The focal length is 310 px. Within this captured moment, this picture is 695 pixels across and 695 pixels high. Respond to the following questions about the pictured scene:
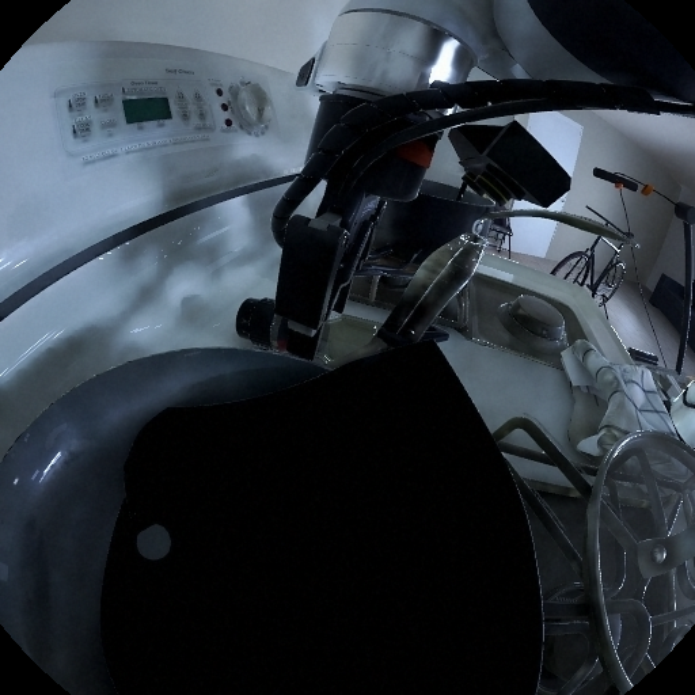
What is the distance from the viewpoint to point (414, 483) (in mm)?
96

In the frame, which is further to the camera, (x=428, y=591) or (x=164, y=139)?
(x=164, y=139)

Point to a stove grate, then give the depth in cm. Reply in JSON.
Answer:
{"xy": [565, 464], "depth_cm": 11.4}

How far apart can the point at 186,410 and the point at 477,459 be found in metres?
0.13

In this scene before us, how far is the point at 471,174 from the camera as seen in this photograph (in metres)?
0.17

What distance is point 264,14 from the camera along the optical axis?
0.37 metres

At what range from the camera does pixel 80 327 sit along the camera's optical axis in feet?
0.58

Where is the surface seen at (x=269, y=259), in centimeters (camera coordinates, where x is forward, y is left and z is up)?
(40.7, 10.9, 12.2)

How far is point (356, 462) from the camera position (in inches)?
4.26

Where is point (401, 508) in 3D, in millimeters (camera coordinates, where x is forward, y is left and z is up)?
(92, -18, -54)

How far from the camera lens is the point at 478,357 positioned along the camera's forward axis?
0.29 meters

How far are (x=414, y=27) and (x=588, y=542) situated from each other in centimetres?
23.5

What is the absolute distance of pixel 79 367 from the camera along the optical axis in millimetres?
181

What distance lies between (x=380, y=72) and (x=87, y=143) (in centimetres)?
17.8

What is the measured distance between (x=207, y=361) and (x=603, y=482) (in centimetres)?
19.8

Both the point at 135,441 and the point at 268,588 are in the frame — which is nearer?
the point at 268,588

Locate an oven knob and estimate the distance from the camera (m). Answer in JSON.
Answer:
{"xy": [259, 109], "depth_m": 0.239}

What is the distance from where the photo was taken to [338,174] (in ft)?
0.47
